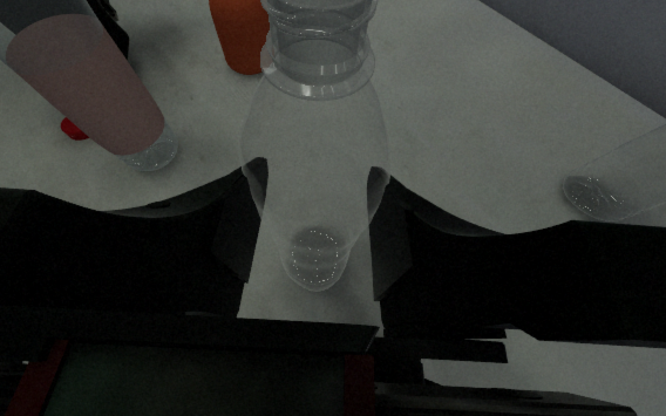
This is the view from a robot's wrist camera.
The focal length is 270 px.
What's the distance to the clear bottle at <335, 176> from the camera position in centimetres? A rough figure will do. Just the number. 9
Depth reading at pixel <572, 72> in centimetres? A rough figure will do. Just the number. 39
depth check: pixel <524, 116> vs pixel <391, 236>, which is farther pixel <524, 116>
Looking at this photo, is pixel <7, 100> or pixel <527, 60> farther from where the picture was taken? pixel <527, 60>
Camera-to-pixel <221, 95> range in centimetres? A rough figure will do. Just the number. 33
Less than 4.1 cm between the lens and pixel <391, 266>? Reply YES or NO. NO
